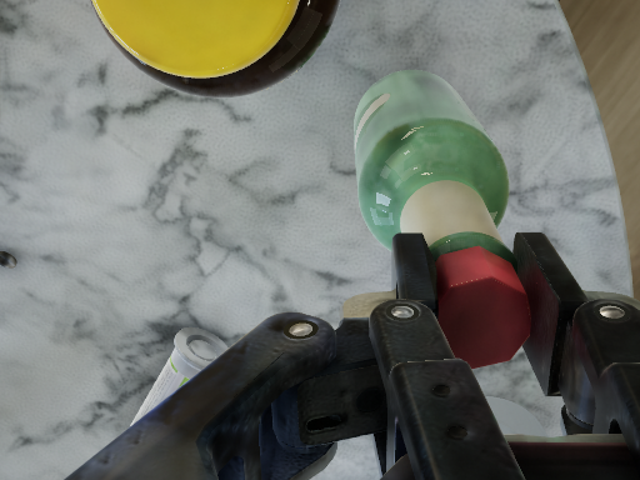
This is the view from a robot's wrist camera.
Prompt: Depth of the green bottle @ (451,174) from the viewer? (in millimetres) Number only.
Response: 207

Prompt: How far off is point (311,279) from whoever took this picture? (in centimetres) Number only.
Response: 38.4

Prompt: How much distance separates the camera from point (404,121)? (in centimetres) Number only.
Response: 22.5

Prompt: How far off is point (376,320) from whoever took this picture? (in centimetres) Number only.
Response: 12.4

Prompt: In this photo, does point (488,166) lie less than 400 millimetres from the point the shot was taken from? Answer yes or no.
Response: Yes

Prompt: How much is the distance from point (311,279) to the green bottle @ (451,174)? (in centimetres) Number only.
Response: 18.7

